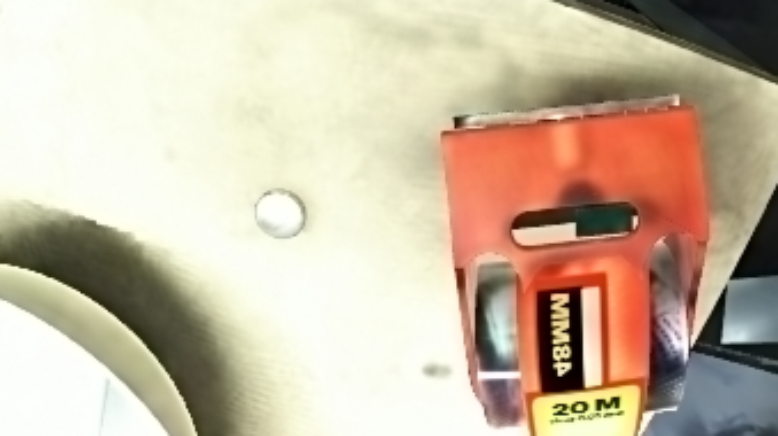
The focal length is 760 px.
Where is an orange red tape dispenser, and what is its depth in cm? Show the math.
Position in the image: (609, 345)
Endpoints: (456, 293), (701, 268)
Span in pixels = sqrt((701 - 456)**2 + (293 - 268)**2) = 246 px
Actual span ~ 5.7 cm
Depth = focal length * actual span / span in pixels = 760 * 5.7 / 246 = 17.6 cm
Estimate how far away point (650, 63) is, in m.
0.20
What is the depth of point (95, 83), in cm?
20.5
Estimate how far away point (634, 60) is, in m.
0.20
